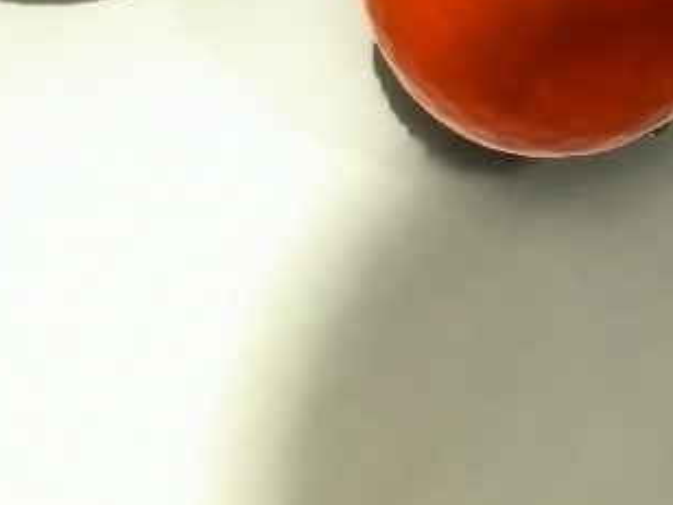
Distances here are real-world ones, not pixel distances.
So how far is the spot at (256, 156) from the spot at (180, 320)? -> ~2.4 centimeters
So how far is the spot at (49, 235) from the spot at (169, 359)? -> ~2.5 centimeters
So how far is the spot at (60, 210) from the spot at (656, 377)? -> ~8.1 centimeters
